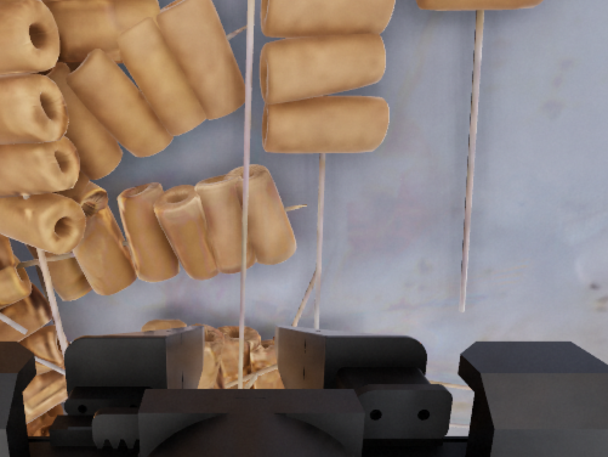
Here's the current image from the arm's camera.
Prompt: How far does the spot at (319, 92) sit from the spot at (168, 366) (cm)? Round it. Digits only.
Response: 10

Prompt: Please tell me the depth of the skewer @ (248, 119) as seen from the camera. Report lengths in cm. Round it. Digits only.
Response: 17

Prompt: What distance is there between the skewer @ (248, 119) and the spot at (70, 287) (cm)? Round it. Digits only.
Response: 11

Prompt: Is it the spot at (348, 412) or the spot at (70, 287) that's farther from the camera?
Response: spot at (70, 287)

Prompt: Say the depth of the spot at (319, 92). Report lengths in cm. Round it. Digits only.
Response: 17

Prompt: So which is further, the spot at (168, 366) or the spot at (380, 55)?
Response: spot at (380, 55)

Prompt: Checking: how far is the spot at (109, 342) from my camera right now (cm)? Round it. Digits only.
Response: 13

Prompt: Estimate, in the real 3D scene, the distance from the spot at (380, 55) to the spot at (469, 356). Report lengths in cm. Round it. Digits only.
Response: 10

